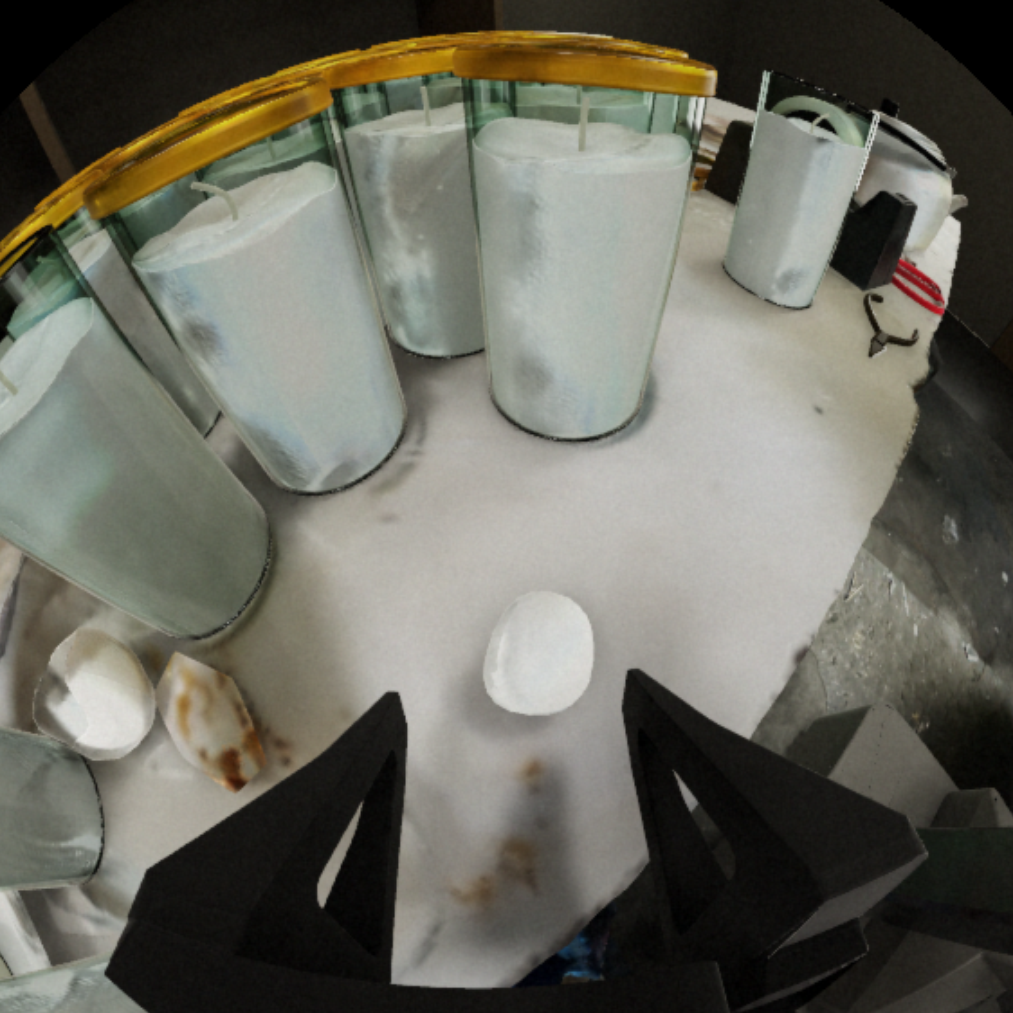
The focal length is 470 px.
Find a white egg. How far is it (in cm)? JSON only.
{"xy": [541, 676], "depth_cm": 12.3}
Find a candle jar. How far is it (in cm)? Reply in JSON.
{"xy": [217, 222], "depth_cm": 7.3}
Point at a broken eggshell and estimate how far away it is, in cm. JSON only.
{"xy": [109, 696], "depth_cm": 11.0}
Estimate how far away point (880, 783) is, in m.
0.544
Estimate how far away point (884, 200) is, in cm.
18.8
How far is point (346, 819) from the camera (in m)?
0.069
